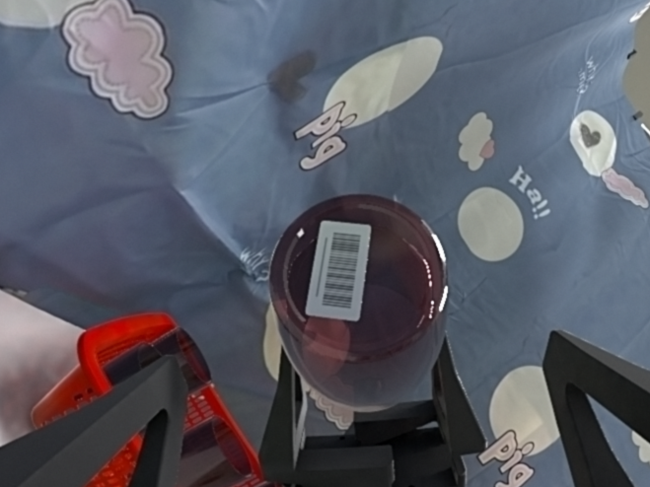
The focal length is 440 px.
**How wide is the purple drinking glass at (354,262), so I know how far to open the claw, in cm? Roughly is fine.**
about 5 centimeters

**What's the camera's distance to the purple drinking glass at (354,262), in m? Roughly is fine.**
about 0.13 meters

